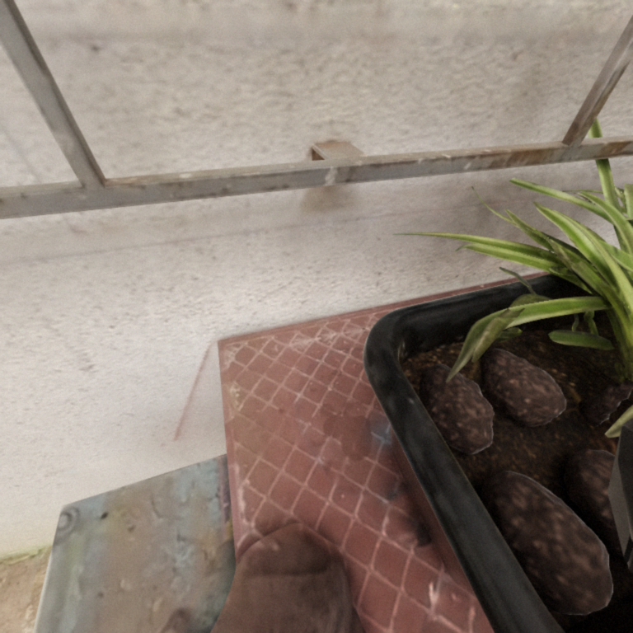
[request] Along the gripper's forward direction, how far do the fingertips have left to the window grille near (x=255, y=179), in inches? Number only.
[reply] 4.8
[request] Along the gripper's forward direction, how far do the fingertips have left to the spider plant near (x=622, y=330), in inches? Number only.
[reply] 4.1
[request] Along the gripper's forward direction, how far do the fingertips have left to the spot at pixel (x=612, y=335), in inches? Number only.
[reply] 6.4
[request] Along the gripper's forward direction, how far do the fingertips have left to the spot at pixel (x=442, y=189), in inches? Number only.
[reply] 10.0
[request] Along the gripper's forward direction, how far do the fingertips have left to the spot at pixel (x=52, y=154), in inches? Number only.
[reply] 5.9
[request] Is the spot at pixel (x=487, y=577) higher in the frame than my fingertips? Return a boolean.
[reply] False
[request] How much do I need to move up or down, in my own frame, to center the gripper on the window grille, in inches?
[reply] 3.2 up
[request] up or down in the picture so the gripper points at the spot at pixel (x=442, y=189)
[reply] up
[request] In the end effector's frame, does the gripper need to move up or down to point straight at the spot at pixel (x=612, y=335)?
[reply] down
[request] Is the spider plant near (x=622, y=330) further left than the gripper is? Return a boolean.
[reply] False
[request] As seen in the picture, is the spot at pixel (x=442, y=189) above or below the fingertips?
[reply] Above
